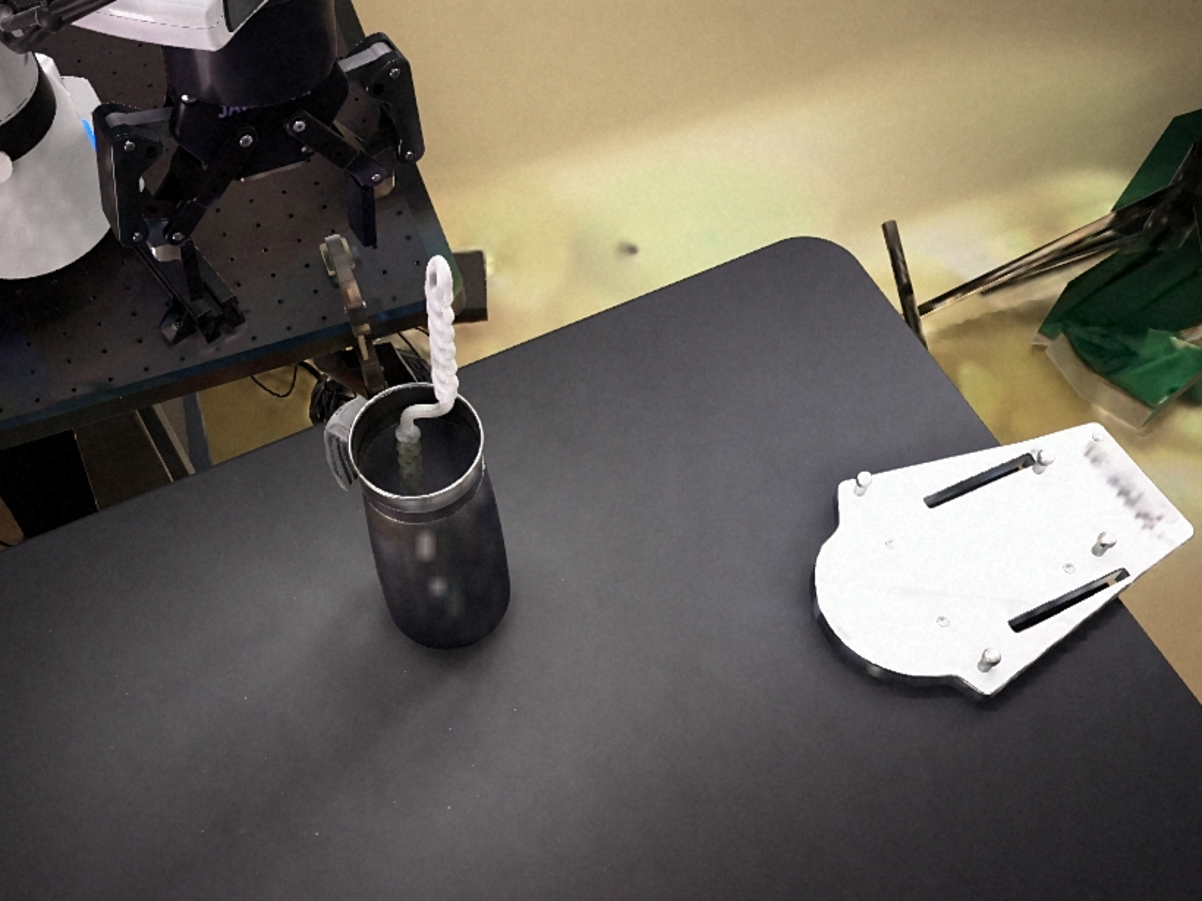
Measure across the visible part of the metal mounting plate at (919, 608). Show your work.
Real span ~ 16.6 cm
Opposite edges: (916, 464), (1057, 644)
Span in the image = sqrt((1057 - 916)**2 + (644 - 464)**2) = 229 px
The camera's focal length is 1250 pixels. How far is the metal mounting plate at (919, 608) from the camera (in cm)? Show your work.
Depth = focal length * real span / span in the image = 1250 * 16.6 / 229 = 90.6 cm
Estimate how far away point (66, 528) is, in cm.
100.8
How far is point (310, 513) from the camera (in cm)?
100.1
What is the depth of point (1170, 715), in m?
0.878
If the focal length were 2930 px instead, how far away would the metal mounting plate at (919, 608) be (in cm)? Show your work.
Depth = focal length * real span / span in the image = 2930 * 16.6 / 229 = 212.4 cm
